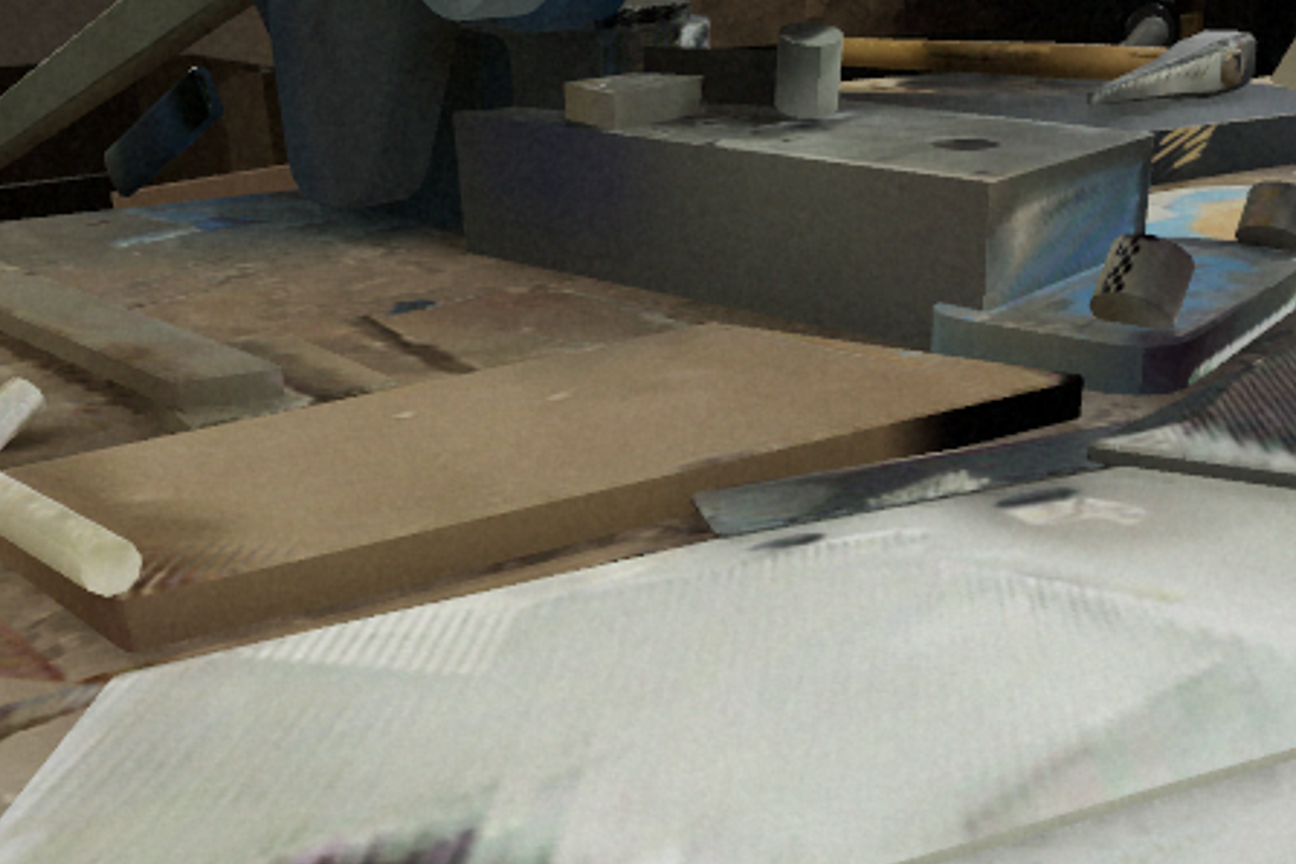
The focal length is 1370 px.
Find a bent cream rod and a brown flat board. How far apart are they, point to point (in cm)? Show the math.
Bent cream rod: at (10, 514), depth ≈ 22.1 cm
Brown flat board: at (404, 497), depth ≈ 23.7 cm
Difference in the image plane ≈ 5.9 cm
Depth difference = 23.7 − 22.1 = 1.6 cm
Distance = √(difference in the image plane² + depth difference²) = √(5.9² + 1.6²) = 6.1 cm
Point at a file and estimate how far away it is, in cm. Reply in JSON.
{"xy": [1, 285], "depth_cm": 36.2}
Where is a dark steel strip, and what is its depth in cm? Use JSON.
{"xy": [935, 485], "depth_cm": 25.3}
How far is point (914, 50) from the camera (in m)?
0.691
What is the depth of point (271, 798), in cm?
16.9
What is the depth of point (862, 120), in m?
0.404
